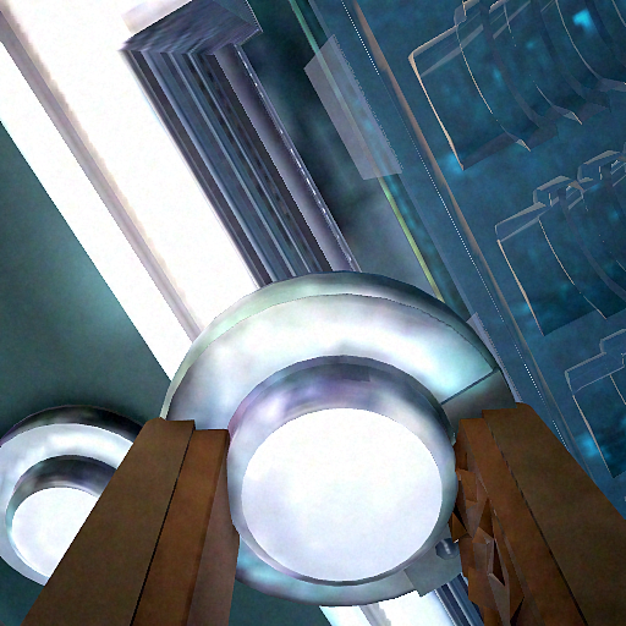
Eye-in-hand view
How far is the surface at (267, 576) from me, looking through this camera?
Answer: The camera is 6.8 centimetres from the surface at (267, 576).
how far away is the surface at (49, 550) from the surface at (51, 407)
Answer: Roughly 2.2 centimetres.
How far is the surface at (462, 443) from where the picture was taken?
Answer: Its depth is about 6.0 centimetres.
Is the surface at (51, 407) further back in the scene than the surface at (207, 377)? Answer yes or no.
Answer: Yes
How far off is the surface at (267, 576) from the surface at (462, 443)?
Answer: 2.3 centimetres or so.
